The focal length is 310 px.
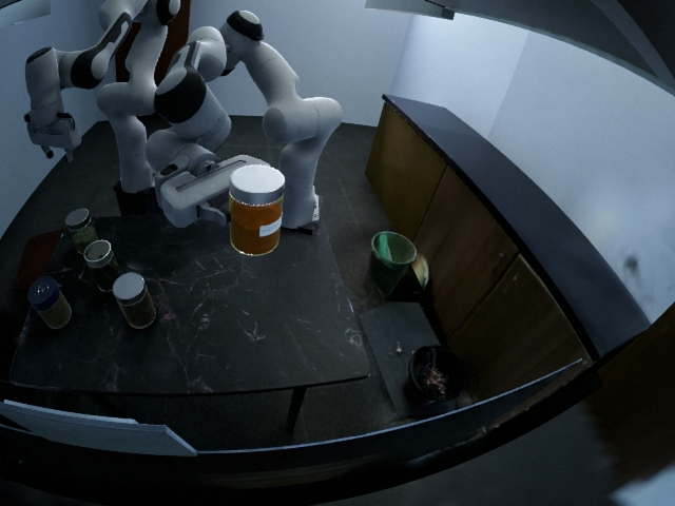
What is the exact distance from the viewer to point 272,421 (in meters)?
1.185

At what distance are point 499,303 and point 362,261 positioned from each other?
946 millimetres

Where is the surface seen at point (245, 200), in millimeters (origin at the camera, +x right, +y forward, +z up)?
(-122, 398, 69)

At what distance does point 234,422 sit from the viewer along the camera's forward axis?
114.2 centimetres

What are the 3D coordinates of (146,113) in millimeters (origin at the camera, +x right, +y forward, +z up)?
(-591, 778, 432)

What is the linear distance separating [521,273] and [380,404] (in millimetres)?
858

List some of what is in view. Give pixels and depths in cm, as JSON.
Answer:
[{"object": "green trash bin", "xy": [383, 259], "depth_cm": 158.6}, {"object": "black round container", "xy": [432, 370], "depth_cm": 134.1}, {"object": "brown cabinet door", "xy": [460, 227], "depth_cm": 155.8}, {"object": "orange-brown powder jar", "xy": [253, 219], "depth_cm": 41.8}, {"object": "large glass jar", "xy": [146, 308], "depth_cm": 60.7}]

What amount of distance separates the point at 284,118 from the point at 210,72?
0.212 metres

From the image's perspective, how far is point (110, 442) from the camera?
248 mm

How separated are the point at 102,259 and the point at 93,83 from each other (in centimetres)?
42.6

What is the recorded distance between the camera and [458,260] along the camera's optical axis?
157.8cm

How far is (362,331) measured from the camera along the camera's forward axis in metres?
1.622

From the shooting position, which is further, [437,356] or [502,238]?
[437,356]

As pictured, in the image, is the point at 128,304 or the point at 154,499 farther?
the point at 154,499

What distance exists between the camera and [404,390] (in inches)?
54.29

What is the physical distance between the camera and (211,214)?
1.406ft

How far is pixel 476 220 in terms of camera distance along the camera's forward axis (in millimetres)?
1434

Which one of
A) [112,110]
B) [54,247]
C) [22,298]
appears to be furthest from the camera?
[22,298]
